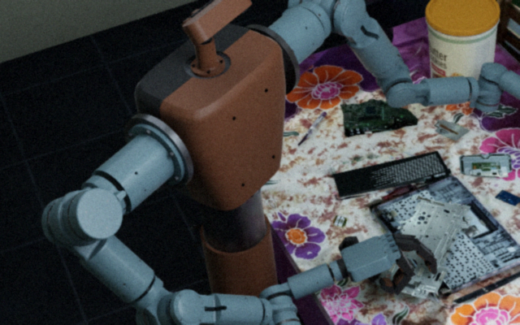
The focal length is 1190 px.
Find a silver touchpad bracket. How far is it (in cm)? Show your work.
Pixel: (479, 162)
Endpoints: (459, 164), (511, 164)
Size in the image = 511 - 459 = 52 px
True size ≈ 12.1 cm
Depth = focal length · true size / size in the image = 1190 · 12.1 / 52 = 276.9 cm
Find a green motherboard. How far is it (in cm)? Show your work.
Pixel: (389, 120)
Endpoints: (343, 120), (409, 110)
Size in the image = √((409 - 343)² + (120 - 110)²) = 67 px
True size ≈ 16.7 cm
Depth = focal length · true size / size in the image = 1190 · 16.7 / 67 = 296.6 cm
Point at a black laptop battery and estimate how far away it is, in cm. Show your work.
Pixel: (353, 182)
Endpoints: (336, 187), (444, 163)
Size in the image = √((444 - 336)² + (187 - 163)²) = 111 px
True size ≈ 26.2 cm
Depth = focal length · true size / size in the image = 1190 · 26.2 / 111 = 280.9 cm
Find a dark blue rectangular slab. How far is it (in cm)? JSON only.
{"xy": [512, 199], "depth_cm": 271.7}
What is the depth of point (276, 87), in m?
2.385
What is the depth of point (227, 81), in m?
2.293
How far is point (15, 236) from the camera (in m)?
3.932
